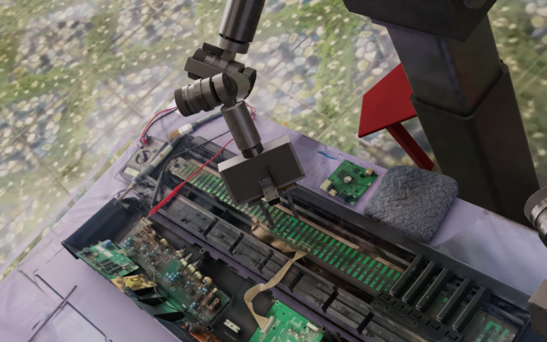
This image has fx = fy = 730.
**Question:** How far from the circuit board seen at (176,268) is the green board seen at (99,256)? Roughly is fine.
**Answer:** 0.2 m.

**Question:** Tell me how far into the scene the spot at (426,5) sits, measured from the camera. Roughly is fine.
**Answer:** 1.2 m.

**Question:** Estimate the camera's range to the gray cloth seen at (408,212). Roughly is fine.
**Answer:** 1.4 m.

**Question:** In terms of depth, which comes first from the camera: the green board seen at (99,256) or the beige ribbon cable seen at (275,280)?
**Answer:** The beige ribbon cable.

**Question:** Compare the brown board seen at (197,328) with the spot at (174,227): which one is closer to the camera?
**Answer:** The brown board seen at (197,328).

